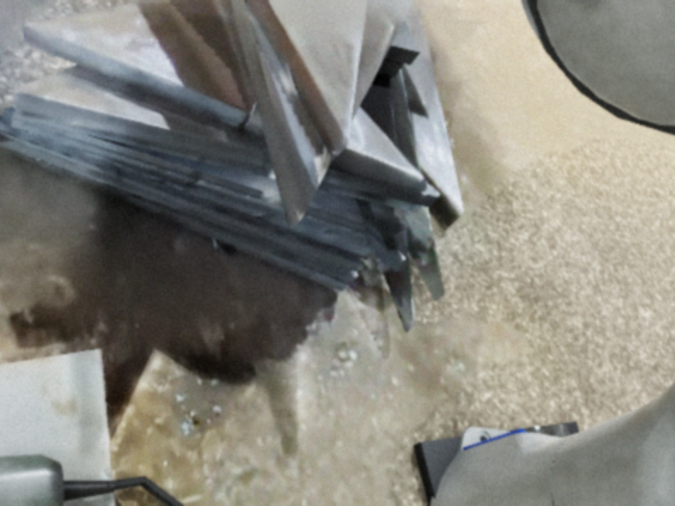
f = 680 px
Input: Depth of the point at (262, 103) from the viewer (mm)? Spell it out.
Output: five hundred thirteen millimetres
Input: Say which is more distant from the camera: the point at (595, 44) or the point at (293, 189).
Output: the point at (293, 189)
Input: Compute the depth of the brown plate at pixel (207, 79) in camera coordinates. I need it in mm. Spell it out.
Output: five hundred sixteen millimetres
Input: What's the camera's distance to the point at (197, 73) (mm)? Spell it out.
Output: five hundred fifteen millimetres
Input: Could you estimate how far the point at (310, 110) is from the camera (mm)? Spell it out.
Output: five hundred sixteen millimetres
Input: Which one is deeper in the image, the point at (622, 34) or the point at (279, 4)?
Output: the point at (279, 4)
